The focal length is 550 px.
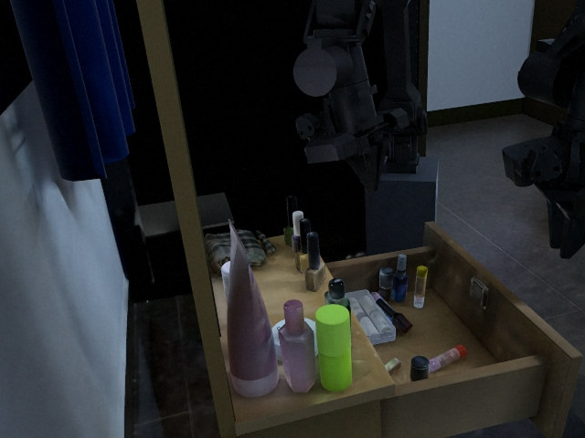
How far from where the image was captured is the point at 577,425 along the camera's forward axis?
1268 mm

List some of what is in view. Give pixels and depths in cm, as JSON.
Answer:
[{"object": "pink perfume bottle", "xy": [299, 368], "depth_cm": 55.8}, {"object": "lime green bottle", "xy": [339, 375], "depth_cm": 56.1}, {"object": "pink lotion tube", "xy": [257, 332], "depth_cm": 53.3}]

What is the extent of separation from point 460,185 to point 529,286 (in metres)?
0.903

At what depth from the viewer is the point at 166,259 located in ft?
6.921

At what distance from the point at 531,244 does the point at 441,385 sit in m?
1.599

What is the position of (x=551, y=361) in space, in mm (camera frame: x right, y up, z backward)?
(317, -175, -660)

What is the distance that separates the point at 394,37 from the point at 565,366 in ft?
1.986

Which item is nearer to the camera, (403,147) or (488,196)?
(403,147)

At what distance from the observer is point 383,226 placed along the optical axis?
3.703 ft

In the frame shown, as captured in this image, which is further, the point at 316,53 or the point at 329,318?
the point at 316,53

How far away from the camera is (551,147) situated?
0.555 metres

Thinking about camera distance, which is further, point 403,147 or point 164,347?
point 164,347

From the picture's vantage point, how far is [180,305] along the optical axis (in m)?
1.889

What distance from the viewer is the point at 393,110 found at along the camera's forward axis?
31.48 inches

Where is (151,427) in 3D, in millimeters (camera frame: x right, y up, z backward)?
(-354, -525, -1394)

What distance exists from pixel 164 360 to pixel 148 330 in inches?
6.94

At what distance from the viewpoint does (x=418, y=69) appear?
183.5 centimetres

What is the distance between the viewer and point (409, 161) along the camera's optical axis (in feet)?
3.589
